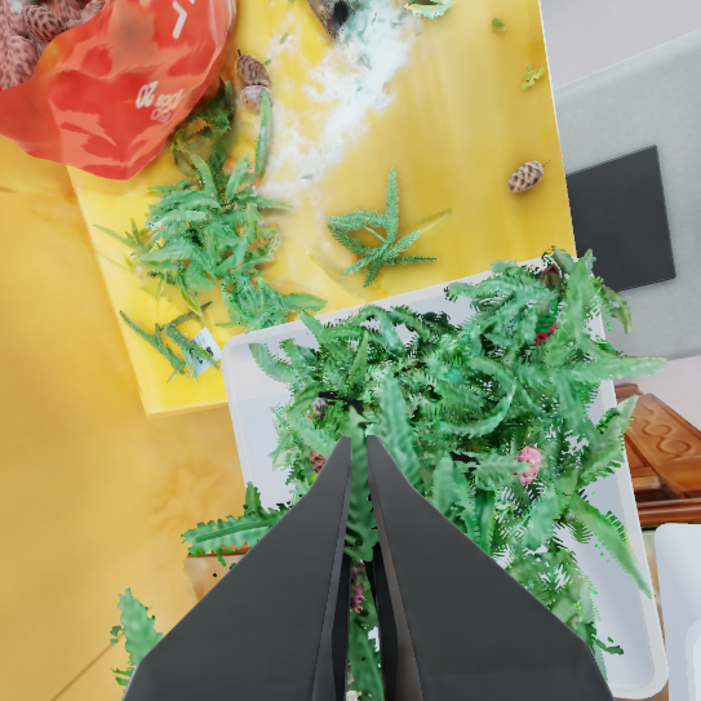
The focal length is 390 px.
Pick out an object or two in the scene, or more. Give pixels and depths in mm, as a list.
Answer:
- bagged pine cone [32, 20]: 352 mm
- green branch [384, 256]: 417 mm
- brown pine cone [244, 71]: 431 mm

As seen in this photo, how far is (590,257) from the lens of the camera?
0.236m

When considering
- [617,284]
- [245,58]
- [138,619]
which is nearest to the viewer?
[138,619]

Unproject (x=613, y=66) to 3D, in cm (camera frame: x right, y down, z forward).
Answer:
(39.4, -42.1, 58.3)

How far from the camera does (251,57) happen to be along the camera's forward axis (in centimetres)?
43.2

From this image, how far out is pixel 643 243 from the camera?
58.5 centimetres

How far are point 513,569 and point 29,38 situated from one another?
615 millimetres

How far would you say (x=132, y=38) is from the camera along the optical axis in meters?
0.297

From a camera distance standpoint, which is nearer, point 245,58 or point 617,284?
point 245,58

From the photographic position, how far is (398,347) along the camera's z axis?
0.298 metres

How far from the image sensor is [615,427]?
0.216m

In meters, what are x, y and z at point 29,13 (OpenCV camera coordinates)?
(-0.269, -0.281, 0.351)

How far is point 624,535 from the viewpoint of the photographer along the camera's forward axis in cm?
23.4

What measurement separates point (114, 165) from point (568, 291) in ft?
1.647

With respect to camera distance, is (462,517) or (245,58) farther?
(245,58)

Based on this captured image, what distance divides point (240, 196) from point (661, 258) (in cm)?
61.4

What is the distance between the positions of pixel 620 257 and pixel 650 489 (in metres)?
0.352

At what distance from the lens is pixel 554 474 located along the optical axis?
25.1 centimetres
